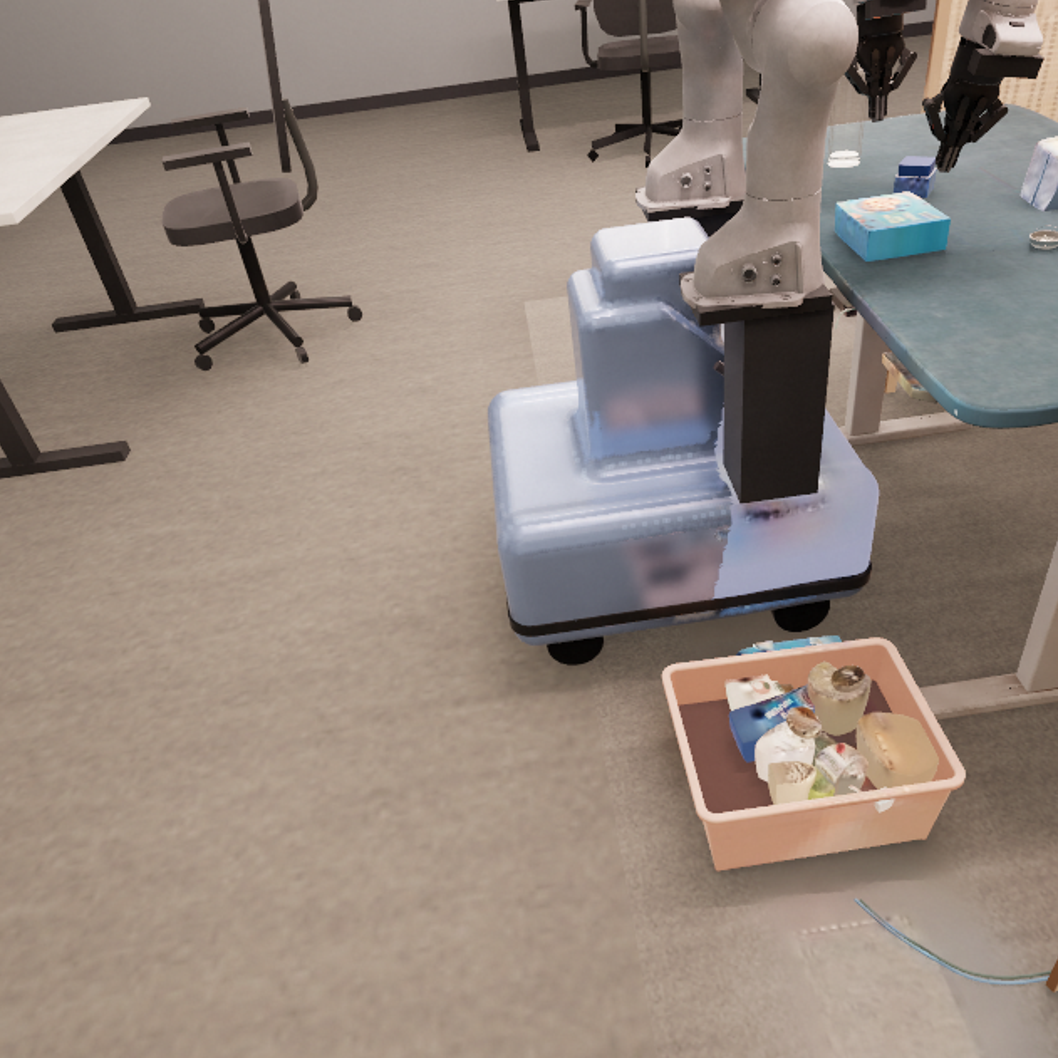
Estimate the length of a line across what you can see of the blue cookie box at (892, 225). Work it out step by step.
True size ≈ 18.7 cm
Opposite edges: (837, 234), (948, 217)
Size in pixels = sqrt((948 - 837)^2 + (234 - 217)^2) = 112 px
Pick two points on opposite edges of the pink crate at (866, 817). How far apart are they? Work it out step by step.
True size ≈ 41.9 cm
Opposite edges: (685, 769), (942, 729)
Size in pixels = sqrt((942 - 685)^2 + (769 - 729)^2) = 260 px
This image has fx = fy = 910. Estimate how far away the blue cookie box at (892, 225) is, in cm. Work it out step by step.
Distance = focal length * true size / size in pixels = 910 * 18.7 / 112 = 151.9 cm
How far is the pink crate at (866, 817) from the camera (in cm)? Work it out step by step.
Distance = focal length * true size / size in pixels = 910 * 41.9 / 260 = 146.7 cm
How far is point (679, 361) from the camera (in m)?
1.635
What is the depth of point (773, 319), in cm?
140.6
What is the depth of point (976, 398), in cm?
114.3
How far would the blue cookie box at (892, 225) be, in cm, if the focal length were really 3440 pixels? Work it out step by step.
Distance = focal length * true size / size in pixels = 3440 * 18.7 / 112 = 574.4 cm
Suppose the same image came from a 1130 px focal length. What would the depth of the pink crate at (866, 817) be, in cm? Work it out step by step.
Distance = focal length * true size / size in pixels = 1130 * 41.9 / 260 = 182.1 cm
